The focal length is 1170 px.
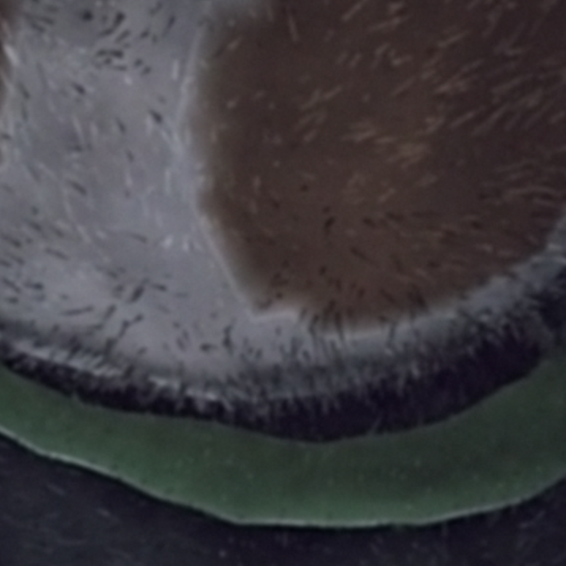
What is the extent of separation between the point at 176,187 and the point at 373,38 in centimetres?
1.1

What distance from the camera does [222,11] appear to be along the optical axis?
0.046 metres

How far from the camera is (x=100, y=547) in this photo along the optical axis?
61 millimetres

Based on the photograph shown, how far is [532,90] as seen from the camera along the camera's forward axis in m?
0.048

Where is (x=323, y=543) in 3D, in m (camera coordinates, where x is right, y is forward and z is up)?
(0.002, 0.059, -0.013)

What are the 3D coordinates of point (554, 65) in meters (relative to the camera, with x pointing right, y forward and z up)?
(0.011, 0.048, 0.009)

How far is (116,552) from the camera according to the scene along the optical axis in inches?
2.39

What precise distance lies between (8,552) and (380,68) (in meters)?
0.035

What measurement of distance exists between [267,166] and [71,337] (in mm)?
16

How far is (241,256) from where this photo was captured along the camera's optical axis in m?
0.051

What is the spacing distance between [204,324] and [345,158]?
0.036 feet

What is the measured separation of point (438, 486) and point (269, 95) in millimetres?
20

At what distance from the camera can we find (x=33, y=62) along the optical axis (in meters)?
0.051

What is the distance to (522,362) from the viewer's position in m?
0.073

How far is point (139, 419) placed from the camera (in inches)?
2.17

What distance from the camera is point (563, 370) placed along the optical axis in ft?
0.198

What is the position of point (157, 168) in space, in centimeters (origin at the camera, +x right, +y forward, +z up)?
(-0.5, 4.9, 0.5)
